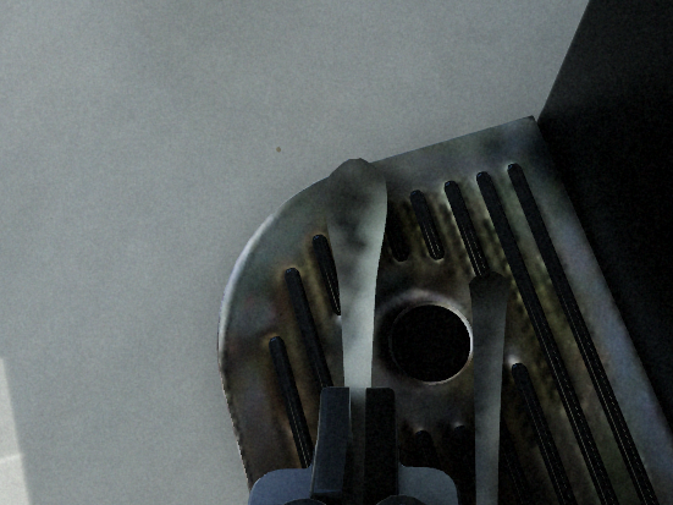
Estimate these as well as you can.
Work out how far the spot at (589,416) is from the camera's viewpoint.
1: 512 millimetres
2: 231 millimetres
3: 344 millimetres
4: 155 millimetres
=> 4
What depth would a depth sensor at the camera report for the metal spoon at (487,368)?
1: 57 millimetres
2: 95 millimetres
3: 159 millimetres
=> 3
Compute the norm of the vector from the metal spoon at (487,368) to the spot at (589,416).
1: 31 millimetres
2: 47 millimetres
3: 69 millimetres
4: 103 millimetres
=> 1
